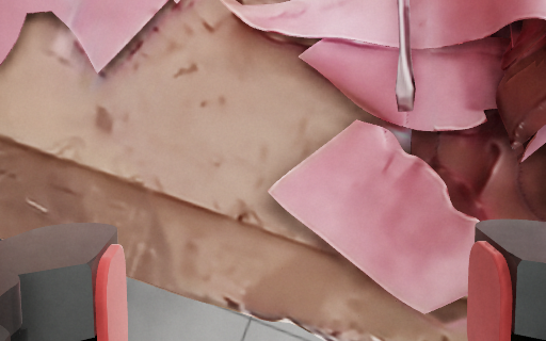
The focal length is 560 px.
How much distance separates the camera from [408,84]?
253 millimetres

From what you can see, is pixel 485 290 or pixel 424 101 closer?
pixel 485 290

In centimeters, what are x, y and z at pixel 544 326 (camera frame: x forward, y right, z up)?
(12.2, 6.0, -3.4)

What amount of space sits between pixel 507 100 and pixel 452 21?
43 millimetres

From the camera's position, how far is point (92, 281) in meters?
0.125

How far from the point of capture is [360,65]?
0.253 meters

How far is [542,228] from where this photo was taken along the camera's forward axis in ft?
0.508

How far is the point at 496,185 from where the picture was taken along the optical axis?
0.835ft

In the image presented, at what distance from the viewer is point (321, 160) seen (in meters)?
0.256

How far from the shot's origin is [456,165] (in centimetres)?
25.6

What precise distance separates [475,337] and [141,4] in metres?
0.202

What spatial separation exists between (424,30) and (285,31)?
6.4 cm

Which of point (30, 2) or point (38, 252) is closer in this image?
point (38, 252)

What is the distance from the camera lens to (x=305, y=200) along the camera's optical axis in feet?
0.818

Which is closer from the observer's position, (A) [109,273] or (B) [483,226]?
(A) [109,273]

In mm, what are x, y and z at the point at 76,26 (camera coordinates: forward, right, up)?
(261, -92, 68)

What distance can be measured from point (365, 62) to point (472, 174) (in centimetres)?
7.1
